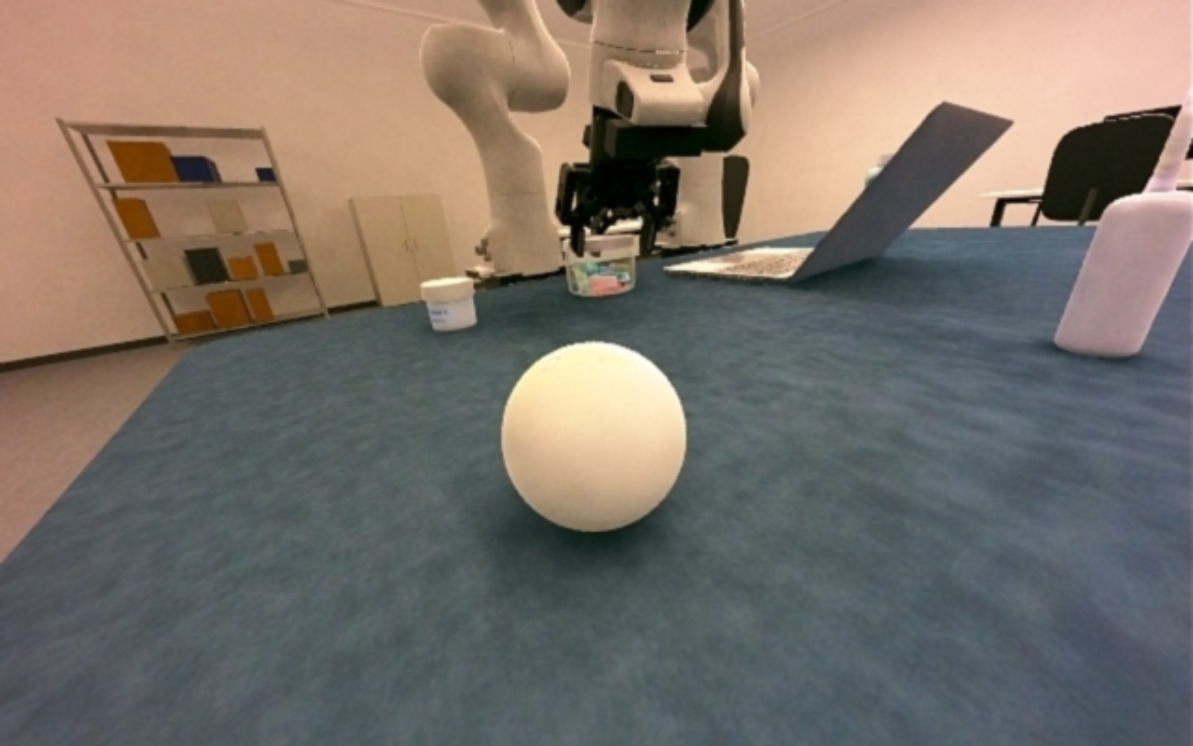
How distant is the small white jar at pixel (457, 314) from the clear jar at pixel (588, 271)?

7.3 inches.

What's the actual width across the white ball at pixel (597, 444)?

2.3 inches.

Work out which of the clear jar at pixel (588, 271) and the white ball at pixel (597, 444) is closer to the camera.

The white ball.

